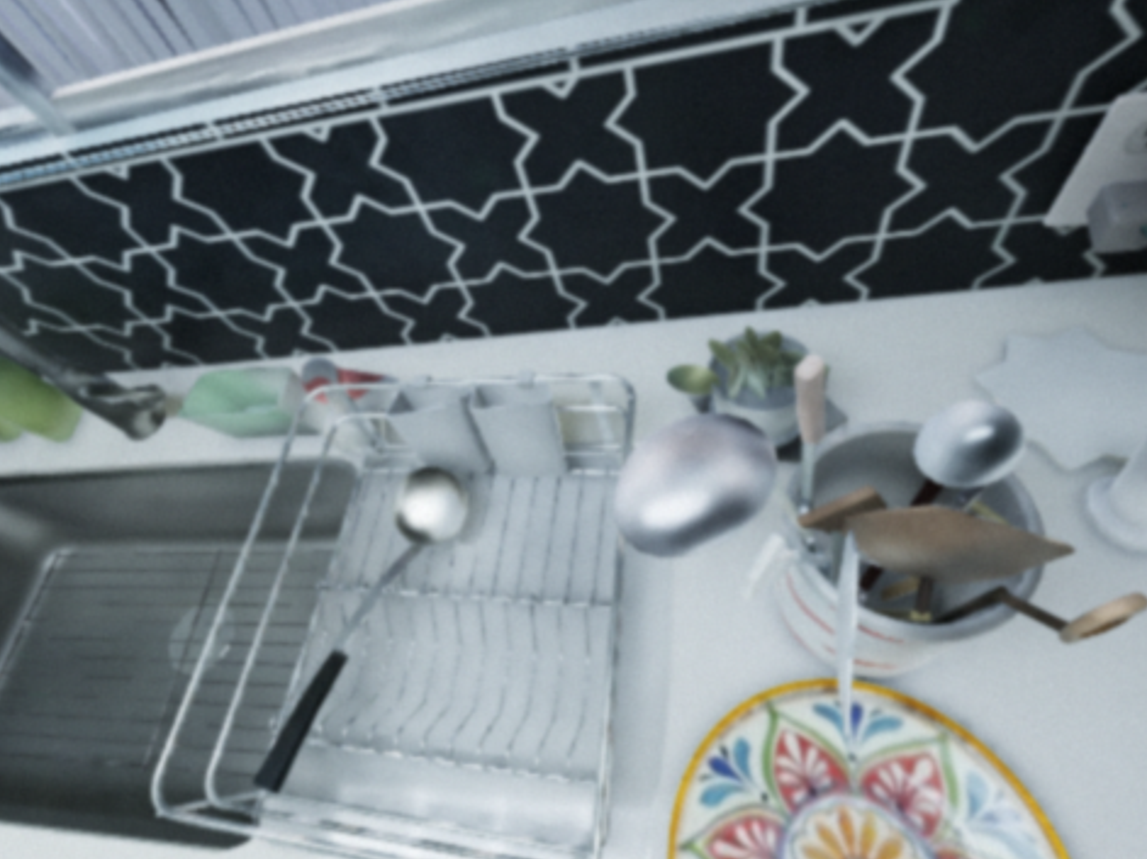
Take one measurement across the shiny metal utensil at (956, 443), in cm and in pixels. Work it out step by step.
Real size ≈ 3.9 cm
Endpoints: (945, 409), (972, 486)
Apparent size = √((972 - 945)² + (486 - 409)²) = 82 px
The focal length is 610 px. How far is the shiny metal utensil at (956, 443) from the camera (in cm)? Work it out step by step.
Depth = focal length · real size / apparent size = 610 · 3.9 / 82 = 29.0 cm
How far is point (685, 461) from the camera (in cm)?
28.0
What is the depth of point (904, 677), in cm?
48.6
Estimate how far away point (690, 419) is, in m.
0.306
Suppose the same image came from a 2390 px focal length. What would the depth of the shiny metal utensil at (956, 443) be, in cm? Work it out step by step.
Depth = focal length · real size / apparent size = 2390 · 3.9 / 82 = 113.7 cm
